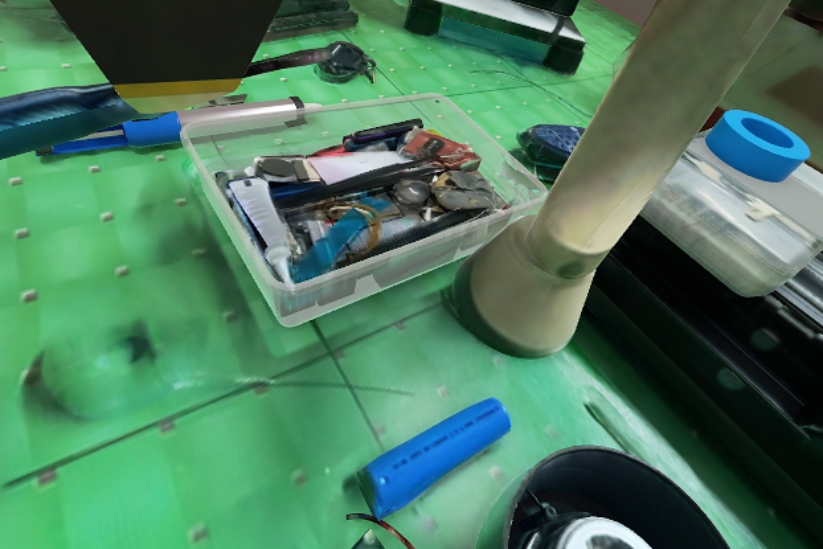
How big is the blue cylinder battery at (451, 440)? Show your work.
True size: about 7.7 cm
Edge pixels: (365, 498), (504, 406)
Size in pixels = sqrt((504 - 365)^2 + (498 - 406)^2) = 167 px
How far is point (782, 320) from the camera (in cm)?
22.9
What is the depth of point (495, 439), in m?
0.20
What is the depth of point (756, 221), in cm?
22.2
